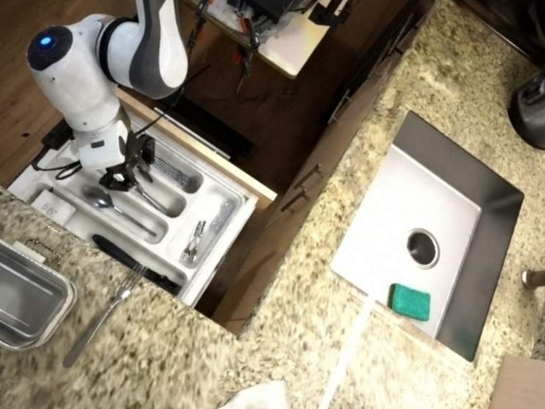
Input: Can you estimate how far the wooden drawer @ (250, 191) is from the teaspoon @ (97, 199)?
Output: Around 0.322 m
Input: What's the camera depth reading for the wooden drawer @ (250, 191)?
Output: Around 0.894 m
Input: What is the Euclidean distance between the sponge @ (409, 307) and the spot at (408, 201)?
Output: Around 0.289 m
Input: Distance of the teaspoon @ (97, 199) from the lens?
Output: Around 0.826 m
Input: the depth at the spot at (172, 113)?
Output: Around 1.739 m
Input: camera to the sponge @ (409, 307) distance pls
Output: Around 0.997 m
Input: What's the depth to the spot at (265, 309)?
Output: Around 0.761 m
